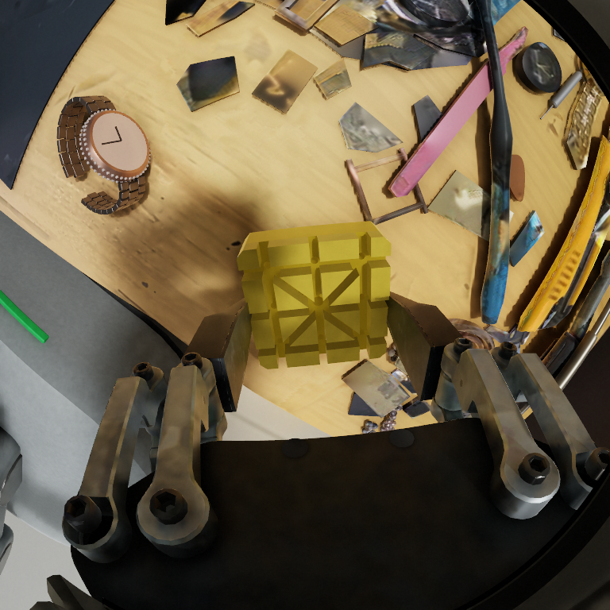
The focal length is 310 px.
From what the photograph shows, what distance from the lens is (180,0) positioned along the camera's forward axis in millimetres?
95

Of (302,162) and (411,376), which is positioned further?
(302,162)

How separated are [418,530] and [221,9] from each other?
0.196 m

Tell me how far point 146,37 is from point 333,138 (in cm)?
11.6

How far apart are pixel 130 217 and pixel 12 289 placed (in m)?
0.208

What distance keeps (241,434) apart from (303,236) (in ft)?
1.732

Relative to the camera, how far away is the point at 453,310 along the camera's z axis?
6.85 inches

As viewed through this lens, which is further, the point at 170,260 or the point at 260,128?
the point at 170,260

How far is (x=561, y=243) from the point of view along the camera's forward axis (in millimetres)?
156

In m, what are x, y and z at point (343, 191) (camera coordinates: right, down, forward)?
(0.019, -0.055, 0.145)

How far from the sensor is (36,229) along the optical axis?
14.3 centimetres

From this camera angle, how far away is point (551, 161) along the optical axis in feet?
0.441

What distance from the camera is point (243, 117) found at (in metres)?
0.128

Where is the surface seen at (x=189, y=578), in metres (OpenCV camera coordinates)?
(-0.016, 0.037, 0.029)

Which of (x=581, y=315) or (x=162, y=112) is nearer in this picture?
(x=162, y=112)

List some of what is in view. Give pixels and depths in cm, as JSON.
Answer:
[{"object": "beige-grey flat scrap", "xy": [469, 198], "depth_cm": 14.4}, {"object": "small flat scrap", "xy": [330, 81], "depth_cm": 12.0}, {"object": "grey-beige rectangular scrap", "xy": [380, 384], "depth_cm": 19.0}, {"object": "yellow utility knife", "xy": [588, 244], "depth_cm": 14.5}]

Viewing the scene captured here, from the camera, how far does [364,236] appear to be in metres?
0.118

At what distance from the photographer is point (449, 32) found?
104 mm
